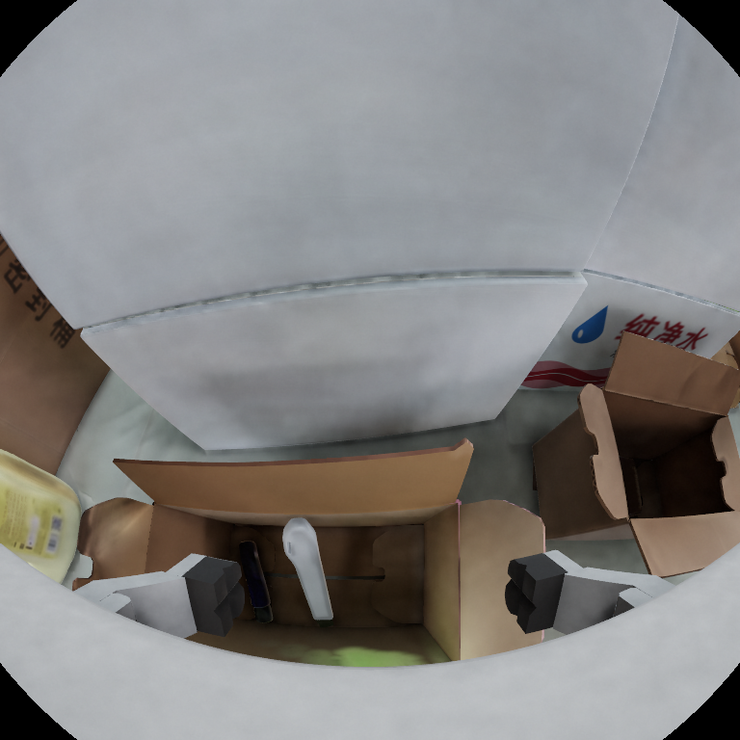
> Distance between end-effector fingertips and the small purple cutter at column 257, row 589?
The gap between the jaw tips and the small purple cutter at column 257, row 589 is about 9.9 in.
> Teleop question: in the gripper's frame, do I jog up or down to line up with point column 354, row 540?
For pointing at point column 354, row 540, the required vertical shift in the gripper frame is down.
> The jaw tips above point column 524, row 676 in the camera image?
Yes.
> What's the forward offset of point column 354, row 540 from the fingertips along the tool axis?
Only counting the approach direction, point column 354, row 540 is forward of the fingertip plane by 8.9 in.
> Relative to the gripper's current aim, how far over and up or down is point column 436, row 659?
In the plane normal to the approach direction, the tool must move to align with point column 436, row 659 by 1.6 in right and 4.4 in down.
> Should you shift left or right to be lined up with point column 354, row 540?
To reach point column 354, row 540, the hand has to go left.
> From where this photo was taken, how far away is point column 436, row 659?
Seen from the camera, point column 436, row 659 lies at a depth of 5.7 in.
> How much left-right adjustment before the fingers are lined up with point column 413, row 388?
With respect to the gripper tips, the lateral displacement of point column 413, row 388 is 1.3 in right.
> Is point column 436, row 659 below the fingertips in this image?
Yes.
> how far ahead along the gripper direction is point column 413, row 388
Along the gripper's pointing direction, point column 413, row 388 lies ahead of the fingertips by 7.1 in.
